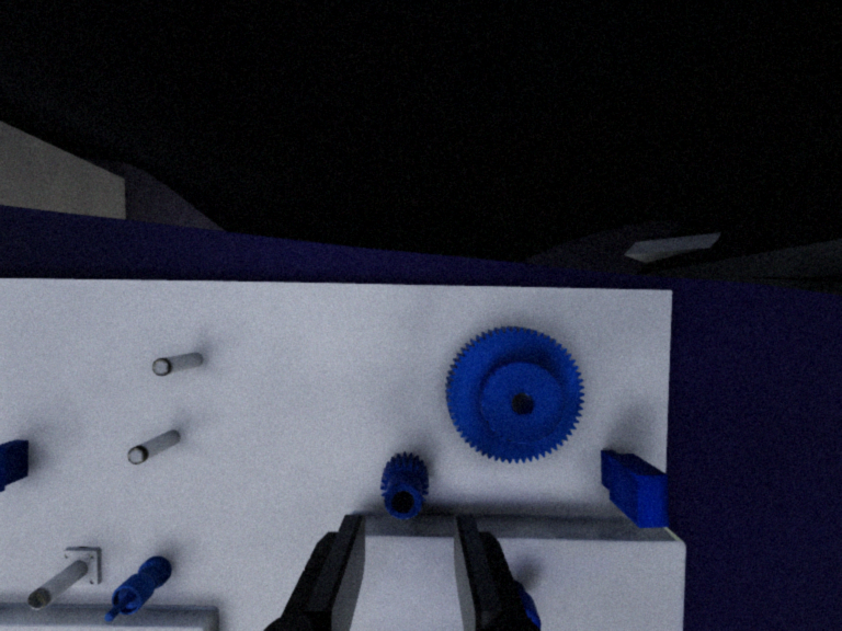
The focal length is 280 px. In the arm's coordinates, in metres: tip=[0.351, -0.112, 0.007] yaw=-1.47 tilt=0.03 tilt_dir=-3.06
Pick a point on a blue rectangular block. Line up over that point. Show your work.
Blue rectangular block: pixel (647, 490)
Going straight down, the gripper lands at: (410, 513)
Offset right in the image ≈ 0.094 m
Offset up in the image ≈ 0.015 m
Image right, in the arm's axes = (cos(yaw), sin(yaw)) = (cos(-1.47), sin(-1.47)) = (0.101, -0.995)
Image up, in the arm's axes = (-sin(yaw), cos(yaw)) = (0.995, 0.101)
Move = offset right * image right + offset up * image up = 0.094 * (0.101, -0.995) + 0.015 * (0.995, 0.101) = (0.024, -0.092) m
Target = tip + move = (0.351, -0.112) + (0.024, -0.092) = (0.375, -0.204) m
Length of the move = sqrt(0.024^2 + (-0.092)^2) = 0.095 m
Lined up already (within 0.02 m)? 0.095 >= 0.02, so no
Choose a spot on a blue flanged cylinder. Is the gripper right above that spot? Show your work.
Blue flanged cylinder: pixel (125, 594)
Going straight down, the gripper lands at: (410, 513)
Offset right in the image ≈ -0.126 m
Offset up in the image ≈ -0.041 m
Image right, in the arm's axes = (cos(yaw), sin(yaw)) = (cos(-1.47), sin(-1.47)) = (0.101, -0.995)
Image up, in the arm's axes = (-sin(yaw), cos(yaw)) = (0.995, 0.101)
Move = offset right * image right + offset up * image up = -0.126 * (0.101, -0.995) + (-0.041) * (0.995, 0.101) = (-0.054, 0.121) m
Target = tip + move = (0.351, -0.112) + (-0.054, 0.121) = (0.297, 0.009) m
Length of the move = sqrt((-0.054)^2 + 0.121^2) = 0.133 m
Lined up (within 0.02 m)? 0.133 >= 0.02, so no
